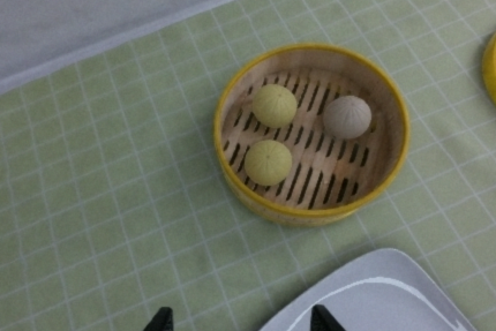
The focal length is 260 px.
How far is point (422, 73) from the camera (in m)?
0.38
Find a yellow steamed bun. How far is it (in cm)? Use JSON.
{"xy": [267, 165], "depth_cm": 29.4}
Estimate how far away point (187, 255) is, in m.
0.34
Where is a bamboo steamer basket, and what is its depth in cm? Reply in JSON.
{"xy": [390, 137], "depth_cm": 32.6}
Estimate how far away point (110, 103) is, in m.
0.41
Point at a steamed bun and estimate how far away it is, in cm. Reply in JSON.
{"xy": [358, 113], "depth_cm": 29.9}
